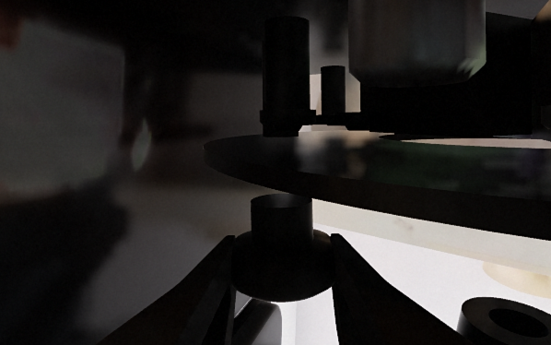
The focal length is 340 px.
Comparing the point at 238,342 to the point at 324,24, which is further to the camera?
the point at 238,342

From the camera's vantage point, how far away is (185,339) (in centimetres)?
6.7

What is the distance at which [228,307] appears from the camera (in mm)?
104

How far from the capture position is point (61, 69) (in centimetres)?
7.8

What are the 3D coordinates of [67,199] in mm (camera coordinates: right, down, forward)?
(-50, 5, 86)

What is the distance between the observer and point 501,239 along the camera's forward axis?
0.69m

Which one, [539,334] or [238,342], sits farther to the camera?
[238,342]

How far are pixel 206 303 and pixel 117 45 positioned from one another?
70 millimetres

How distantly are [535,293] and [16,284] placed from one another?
903mm

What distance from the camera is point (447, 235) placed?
74.7 centimetres

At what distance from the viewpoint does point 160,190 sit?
0.389 ft

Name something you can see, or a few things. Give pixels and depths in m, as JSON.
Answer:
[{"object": "black knob", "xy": [273, 271], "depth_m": 0.097}]

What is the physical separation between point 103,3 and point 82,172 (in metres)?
0.04

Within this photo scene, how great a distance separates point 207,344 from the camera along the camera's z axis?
99mm

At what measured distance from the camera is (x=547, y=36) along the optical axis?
5.9 centimetres

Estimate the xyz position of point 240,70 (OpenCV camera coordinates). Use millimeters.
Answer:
(-17, -54, 165)

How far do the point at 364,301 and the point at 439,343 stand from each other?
0.02 m
